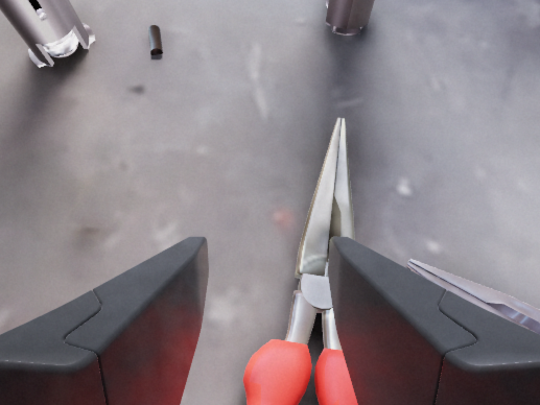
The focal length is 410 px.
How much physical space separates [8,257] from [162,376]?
118mm

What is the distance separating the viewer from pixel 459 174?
0.549 feet

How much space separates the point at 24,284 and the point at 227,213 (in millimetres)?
78

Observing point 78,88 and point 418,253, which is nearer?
point 418,253

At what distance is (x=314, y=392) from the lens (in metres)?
0.137

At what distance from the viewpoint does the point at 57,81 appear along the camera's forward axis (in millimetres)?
182

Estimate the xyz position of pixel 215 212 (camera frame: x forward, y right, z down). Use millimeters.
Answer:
(160, -21, 4)

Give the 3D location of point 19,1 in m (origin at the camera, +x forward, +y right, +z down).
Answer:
(0.152, -0.095, -0.076)

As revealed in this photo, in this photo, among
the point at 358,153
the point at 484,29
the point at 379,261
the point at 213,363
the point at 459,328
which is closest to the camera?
the point at 459,328

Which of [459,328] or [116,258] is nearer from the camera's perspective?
[459,328]

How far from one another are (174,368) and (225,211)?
9.3 centimetres

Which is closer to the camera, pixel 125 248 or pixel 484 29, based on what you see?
pixel 125 248

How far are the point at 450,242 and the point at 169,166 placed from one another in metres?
0.115

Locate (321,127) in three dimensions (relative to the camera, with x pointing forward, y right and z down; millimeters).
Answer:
(174, 22, -32)

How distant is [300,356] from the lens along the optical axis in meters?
0.129

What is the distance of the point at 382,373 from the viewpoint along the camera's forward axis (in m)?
0.063

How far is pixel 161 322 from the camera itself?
0.064m

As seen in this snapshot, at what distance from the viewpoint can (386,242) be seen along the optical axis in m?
0.156

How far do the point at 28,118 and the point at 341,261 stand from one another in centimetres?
15.9

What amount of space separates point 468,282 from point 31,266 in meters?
0.159

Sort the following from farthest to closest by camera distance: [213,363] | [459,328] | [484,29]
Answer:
[484,29], [213,363], [459,328]

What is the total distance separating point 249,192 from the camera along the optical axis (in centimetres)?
16.4

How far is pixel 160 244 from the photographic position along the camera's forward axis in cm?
15.5
